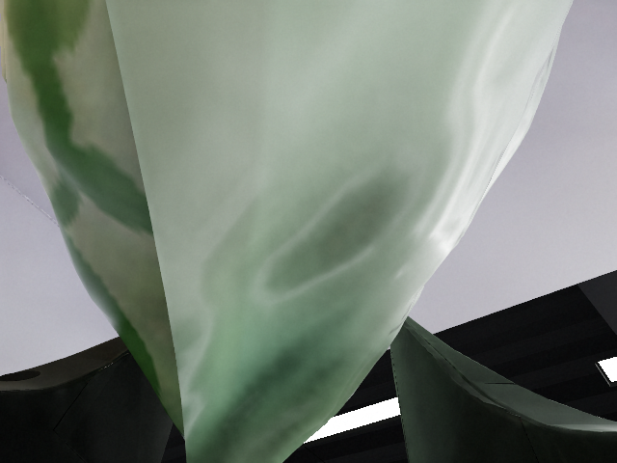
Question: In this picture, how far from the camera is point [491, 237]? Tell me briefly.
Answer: Along the camera's viewing axis, point [491, 237] is 80.7 cm out.

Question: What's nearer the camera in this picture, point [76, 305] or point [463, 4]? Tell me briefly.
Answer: From the camera's viewpoint, the closer of point [76, 305] and point [463, 4] is point [463, 4].

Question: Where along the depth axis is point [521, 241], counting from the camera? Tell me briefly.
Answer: From the lens, point [521, 241] is about 80.9 cm away.

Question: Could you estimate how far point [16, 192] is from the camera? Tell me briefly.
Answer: Along the camera's viewing axis, point [16, 192] is 80.7 cm out.

